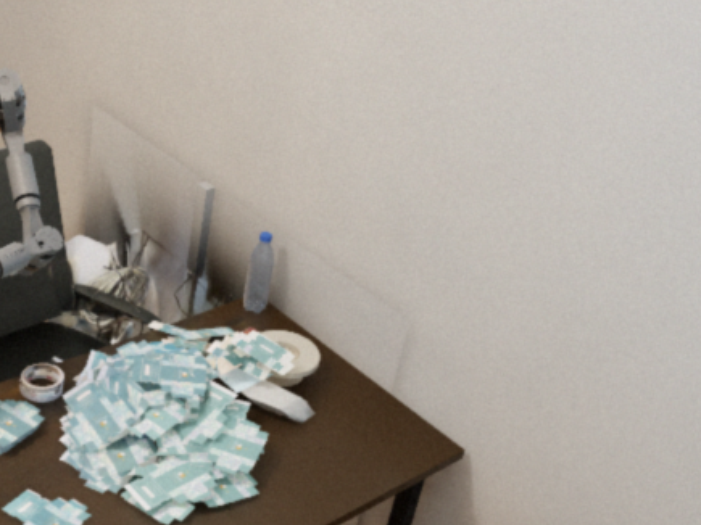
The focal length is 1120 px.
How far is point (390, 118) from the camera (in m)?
2.43
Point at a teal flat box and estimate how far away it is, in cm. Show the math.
Pixel: (192, 384)
Opposite edges: (132, 375), (206, 375)
Apparent size = 206 − 132 = 74 px
Actual size ≈ 16.2 cm
Distance from the camera = focal length × actual size / apparent size = 1120 × 16.2 / 74 = 245.2 cm
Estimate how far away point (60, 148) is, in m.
3.59
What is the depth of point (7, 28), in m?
3.67
